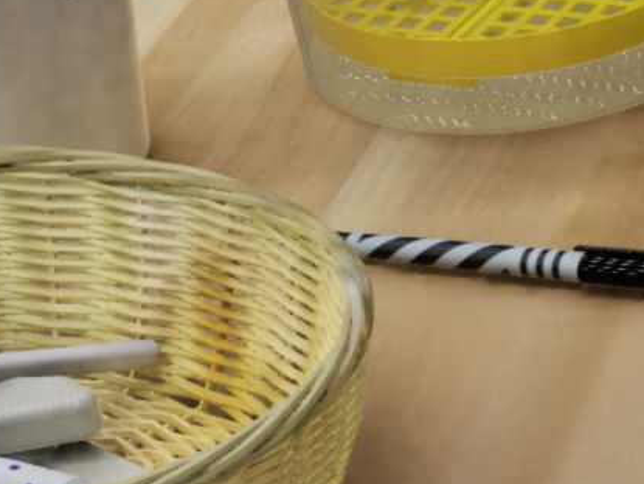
how far is it the striped marker at (458, 255) to pixel (70, 349) Answer: My estimate is 0.117 m.
Can you tell how far pixel (100, 363) is from the camera? Answer: I'd say 0.731 m.
What distance is the striped marker at (458, 255) from the camera at? Answer: Looks like 0.774 m.
Find out if pixel (166, 213) is farther than 0.3 m from the camera
Write 1 for yes and 0 for no. Answer: 1
Please report the distance between the lens and pixel (70, 349). Answer: 0.730 m, roughly.
For this image, is pixel (394, 297) less than 0.39 m away from the camera? Write 1 for yes and 0 for no. Answer: 0
Depth to pixel (405, 137), please. Answer: Maybe 0.861 m.
Now find how far pixel (245, 10) is from pixel (166, 213). Answer: The distance is about 0.252 m.
